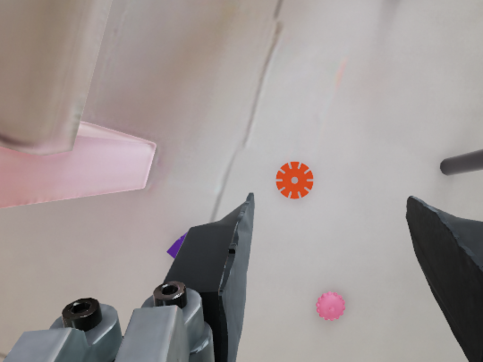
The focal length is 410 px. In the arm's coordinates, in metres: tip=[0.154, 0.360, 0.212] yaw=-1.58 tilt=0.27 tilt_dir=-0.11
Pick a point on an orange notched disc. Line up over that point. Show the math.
Orange notched disc: pixel (293, 188)
Spot straight below the gripper: (300, 168)
Gap right in the picture ≈ -0.006 m
Gap up in the picture ≈ -0.017 m
Picture right, in the arm's axes = (cos(yaw), sin(yaw)) = (cos(-1.58), sin(-1.58)) = (-0.009, -1.000)
Picture up, in the arm's axes = (-sin(yaw), cos(yaw)) = (1.000, -0.009)
Move = gap right · picture right + gap up · picture up = -0.006 · (-0.009, -1.000) + (-0.017) · (1.000, -0.009) = (-0.017, 0.006) m
Goal = tip + move = (0.154, 0.360) + (-0.017, 0.006) = (0.137, 0.366) m
Length of the move = √((-0.017)² + 0.006²) = 0.018 m
Lined up already (within 0.02 m)? 0.018 < 0.02, so yes
